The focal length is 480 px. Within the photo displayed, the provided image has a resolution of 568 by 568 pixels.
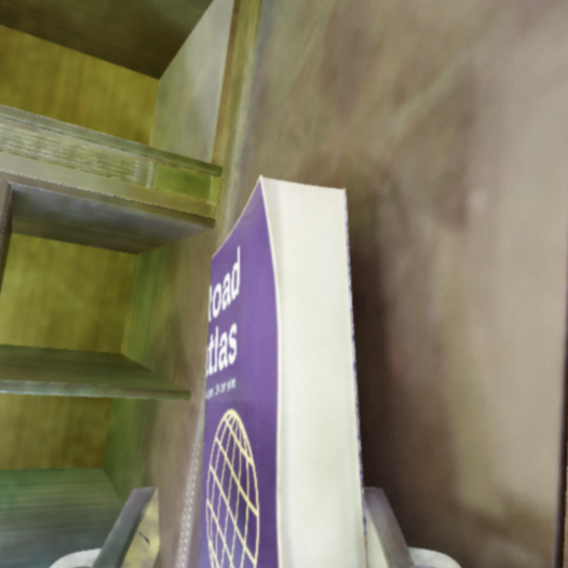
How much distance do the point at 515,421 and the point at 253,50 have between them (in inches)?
11.39

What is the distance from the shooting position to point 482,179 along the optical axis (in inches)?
5.74

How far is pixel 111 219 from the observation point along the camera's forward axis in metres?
0.344

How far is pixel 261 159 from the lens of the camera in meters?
0.288

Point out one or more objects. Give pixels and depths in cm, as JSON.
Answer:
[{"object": "book", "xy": [298, 302], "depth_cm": 15.4}]

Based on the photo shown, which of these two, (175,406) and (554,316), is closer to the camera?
(554,316)

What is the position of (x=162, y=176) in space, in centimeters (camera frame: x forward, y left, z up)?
(31.1, 8.0, 7.1)

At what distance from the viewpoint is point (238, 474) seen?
160 millimetres

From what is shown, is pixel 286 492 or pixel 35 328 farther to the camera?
pixel 35 328

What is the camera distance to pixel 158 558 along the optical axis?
1.080ft

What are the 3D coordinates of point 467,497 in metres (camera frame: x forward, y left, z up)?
(0.136, -0.050, -0.058)

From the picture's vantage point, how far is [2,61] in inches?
18.87

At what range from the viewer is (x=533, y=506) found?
0.120 m

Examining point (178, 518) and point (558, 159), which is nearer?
point (558, 159)

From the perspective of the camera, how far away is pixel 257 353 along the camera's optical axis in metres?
0.157

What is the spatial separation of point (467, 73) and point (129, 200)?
8.53 inches

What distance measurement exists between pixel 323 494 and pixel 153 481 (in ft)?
0.860

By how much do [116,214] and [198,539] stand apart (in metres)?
0.209
